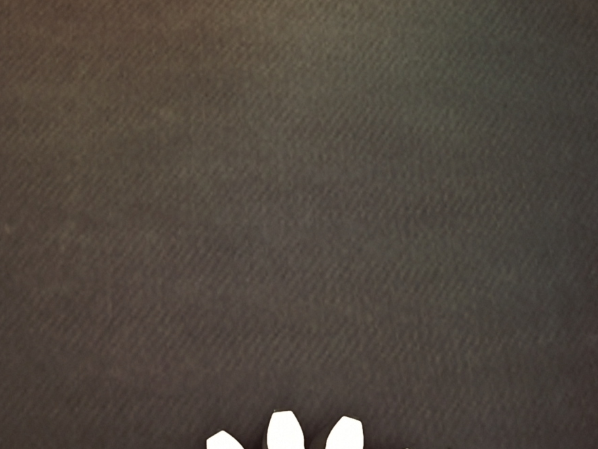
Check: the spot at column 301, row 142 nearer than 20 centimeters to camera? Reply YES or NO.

YES

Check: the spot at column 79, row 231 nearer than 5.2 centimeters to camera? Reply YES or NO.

NO

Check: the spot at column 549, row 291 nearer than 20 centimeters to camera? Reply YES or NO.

YES

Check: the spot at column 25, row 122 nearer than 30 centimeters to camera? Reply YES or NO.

YES

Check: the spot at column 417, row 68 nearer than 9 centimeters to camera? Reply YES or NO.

NO

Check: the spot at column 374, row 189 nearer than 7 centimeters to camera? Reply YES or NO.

NO

